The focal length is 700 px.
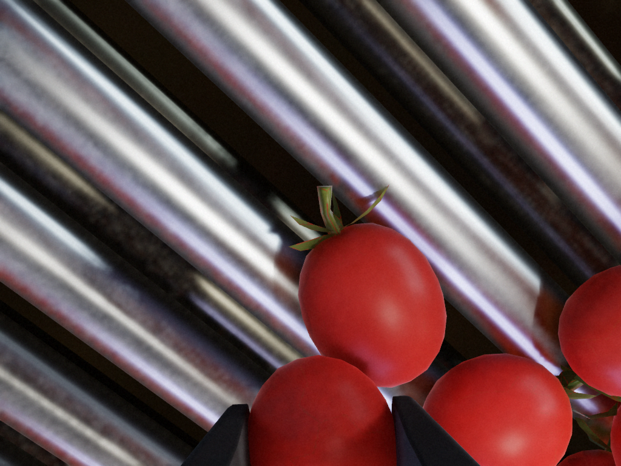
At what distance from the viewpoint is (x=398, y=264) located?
0.123 meters

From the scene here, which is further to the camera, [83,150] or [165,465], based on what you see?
[165,465]

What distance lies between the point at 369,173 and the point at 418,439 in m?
0.054

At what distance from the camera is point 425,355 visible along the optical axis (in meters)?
0.126

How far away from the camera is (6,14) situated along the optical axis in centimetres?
12.1

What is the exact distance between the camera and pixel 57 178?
0.201m

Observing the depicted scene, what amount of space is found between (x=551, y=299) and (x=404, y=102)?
0.074 m

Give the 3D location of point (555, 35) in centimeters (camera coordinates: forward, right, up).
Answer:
(12.5, 4.4, 3.5)

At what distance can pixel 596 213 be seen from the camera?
13.6 cm

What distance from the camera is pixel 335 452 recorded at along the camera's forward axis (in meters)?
0.100

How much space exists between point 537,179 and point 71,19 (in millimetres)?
136

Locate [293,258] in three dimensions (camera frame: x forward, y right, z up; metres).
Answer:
(0.143, -0.003, -0.005)

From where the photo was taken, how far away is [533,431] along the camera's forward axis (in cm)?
13.3

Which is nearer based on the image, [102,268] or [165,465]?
[102,268]

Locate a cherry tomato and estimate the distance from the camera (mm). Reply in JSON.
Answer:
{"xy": [373, 329], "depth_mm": 121}

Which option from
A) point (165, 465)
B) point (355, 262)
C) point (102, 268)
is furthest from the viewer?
point (165, 465)

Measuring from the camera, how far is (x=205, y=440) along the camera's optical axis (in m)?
0.096

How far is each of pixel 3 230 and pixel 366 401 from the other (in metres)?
0.081
